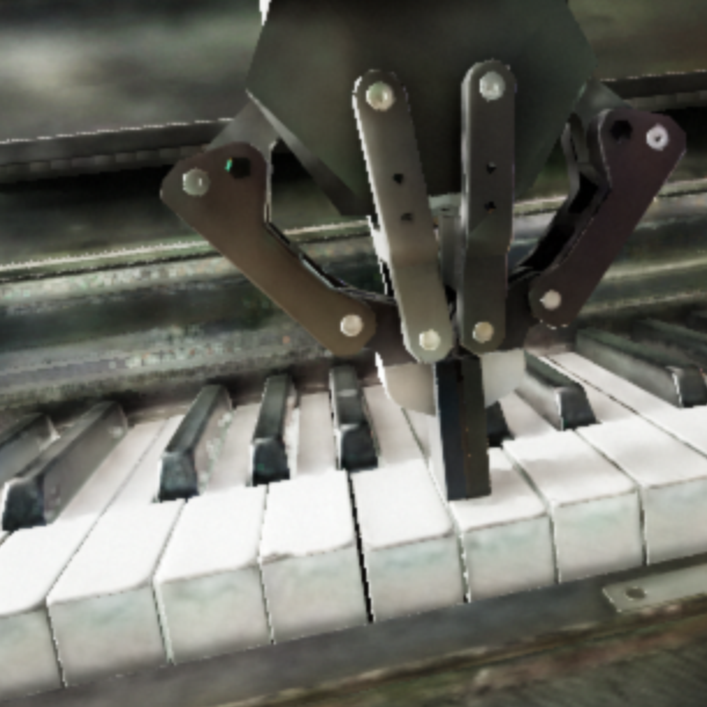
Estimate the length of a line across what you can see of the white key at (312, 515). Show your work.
Real size: about 2.3 cm
Opposite edges: (264, 522), (352, 510)
Size in pixels = sqrt((352 - 264)^2 + (522 - 510)^2) = 89 px
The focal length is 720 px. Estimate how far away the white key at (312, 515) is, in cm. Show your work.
Depth = focal length * real size / size in pixels = 720 * 2.3 / 89 = 18.6 cm
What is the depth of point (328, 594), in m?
0.172
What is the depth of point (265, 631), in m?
0.170
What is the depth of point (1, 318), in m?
0.292
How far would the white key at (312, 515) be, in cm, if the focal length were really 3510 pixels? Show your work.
Depth = focal length * real size / size in pixels = 3510 * 2.3 / 89 = 90.7 cm
